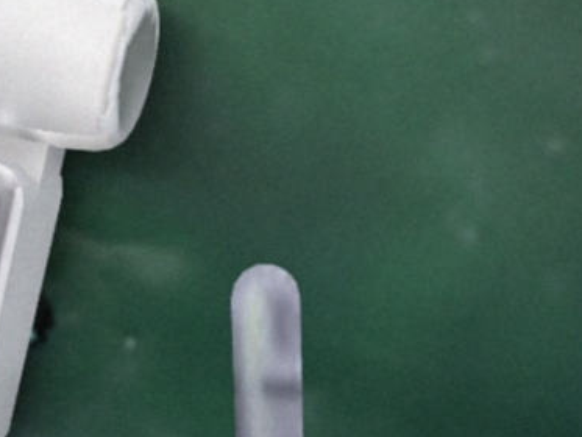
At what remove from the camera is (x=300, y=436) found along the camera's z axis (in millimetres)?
147

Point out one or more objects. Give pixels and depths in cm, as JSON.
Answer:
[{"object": "dryer", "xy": [85, 47], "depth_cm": 20.9}]

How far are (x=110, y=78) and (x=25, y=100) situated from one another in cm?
2.4

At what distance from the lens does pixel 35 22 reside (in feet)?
0.679

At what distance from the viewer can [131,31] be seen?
217mm

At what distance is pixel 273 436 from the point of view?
0.147 m

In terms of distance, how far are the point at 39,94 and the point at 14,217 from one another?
0.121 feet

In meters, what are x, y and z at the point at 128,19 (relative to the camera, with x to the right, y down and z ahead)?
(-0.044, -0.054, 0.215)

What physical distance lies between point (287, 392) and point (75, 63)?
11.3 centimetres

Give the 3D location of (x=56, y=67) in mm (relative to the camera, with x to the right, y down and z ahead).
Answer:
(-62, -40, 209)

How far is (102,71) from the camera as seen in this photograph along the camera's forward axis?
21.1 cm

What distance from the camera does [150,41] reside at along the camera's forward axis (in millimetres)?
241

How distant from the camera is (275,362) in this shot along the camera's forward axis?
0.478 ft

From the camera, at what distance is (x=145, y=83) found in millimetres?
250
